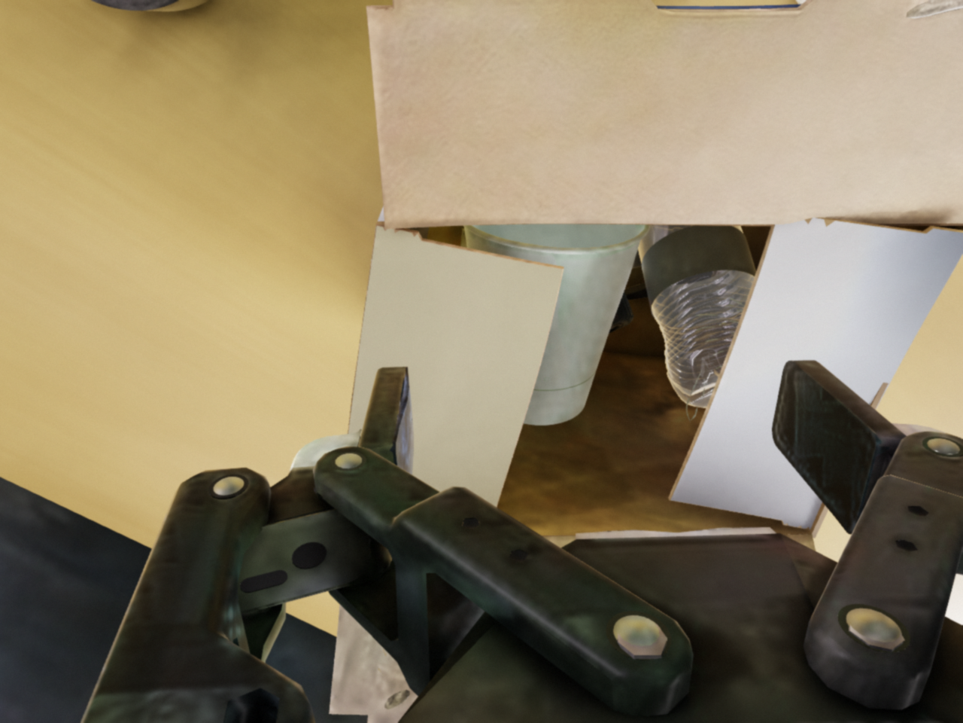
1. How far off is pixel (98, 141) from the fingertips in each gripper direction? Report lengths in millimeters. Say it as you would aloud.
left two hundred seventy-seven millimetres, up fourteen millimetres and forward three hundred fifty-one millimetres
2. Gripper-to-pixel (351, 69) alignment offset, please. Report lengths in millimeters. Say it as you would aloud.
left one hundred millimetres and up fifty-nine millimetres
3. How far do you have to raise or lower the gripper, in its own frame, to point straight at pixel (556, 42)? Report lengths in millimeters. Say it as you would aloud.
up seventy-five millimetres
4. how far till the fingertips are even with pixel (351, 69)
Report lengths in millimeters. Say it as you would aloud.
three hundred forty-six millimetres
